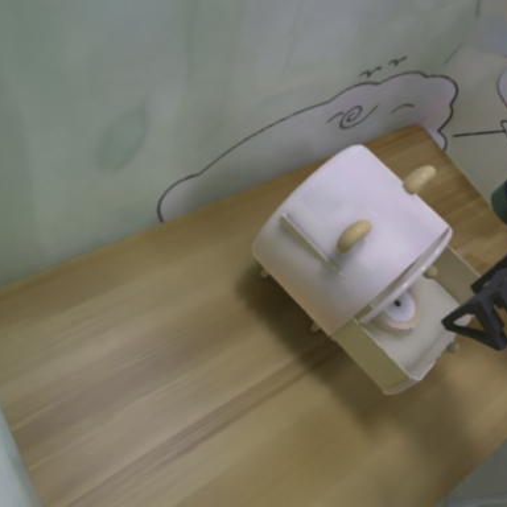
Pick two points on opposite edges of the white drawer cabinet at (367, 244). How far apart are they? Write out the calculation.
Physical size ≈ 30.9 cm
Edge pixels: (306, 178), (455, 338)
Size in the image = √((455 - 306)² + (338 - 178)²) = 219 px
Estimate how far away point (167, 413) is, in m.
0.706
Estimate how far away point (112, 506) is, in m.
0.634
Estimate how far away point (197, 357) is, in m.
0.757
